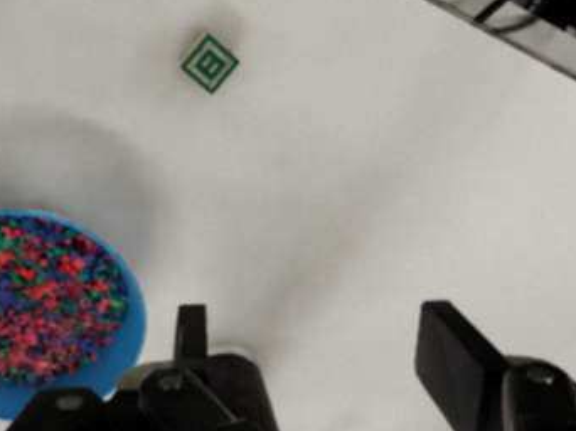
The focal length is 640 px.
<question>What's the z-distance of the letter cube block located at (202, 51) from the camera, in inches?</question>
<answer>It's 16.5 in away.</answer>
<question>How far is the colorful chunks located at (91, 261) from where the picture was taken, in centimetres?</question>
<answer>I'd estimate 43.6 cm.</answer>
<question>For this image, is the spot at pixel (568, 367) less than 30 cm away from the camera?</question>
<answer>no</answer>
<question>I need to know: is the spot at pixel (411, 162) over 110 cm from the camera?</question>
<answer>no</answer>
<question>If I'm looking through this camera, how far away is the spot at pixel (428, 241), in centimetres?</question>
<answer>55.5 cm from the camera.</answer>
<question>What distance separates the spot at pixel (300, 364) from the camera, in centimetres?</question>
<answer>The camera is 58.0 cm from the spot at pixel (300, 364).</answer>
